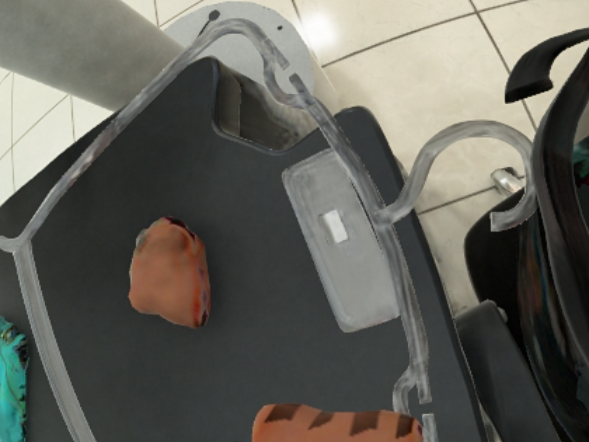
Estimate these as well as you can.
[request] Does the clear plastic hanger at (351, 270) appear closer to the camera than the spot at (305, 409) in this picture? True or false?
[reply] false
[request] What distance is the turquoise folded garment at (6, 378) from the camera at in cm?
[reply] 35.4 centimetres
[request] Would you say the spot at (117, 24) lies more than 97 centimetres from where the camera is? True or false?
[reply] false
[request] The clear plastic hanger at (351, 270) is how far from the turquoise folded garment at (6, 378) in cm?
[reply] 41.2 centimetres
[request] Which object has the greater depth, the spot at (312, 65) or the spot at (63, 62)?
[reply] the spot at (312, 65)
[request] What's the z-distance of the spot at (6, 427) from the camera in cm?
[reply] 35.8 centimetres
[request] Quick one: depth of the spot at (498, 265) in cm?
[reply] 42.1 centimetres
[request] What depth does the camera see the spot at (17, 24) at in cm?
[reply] 34.1 centimetres
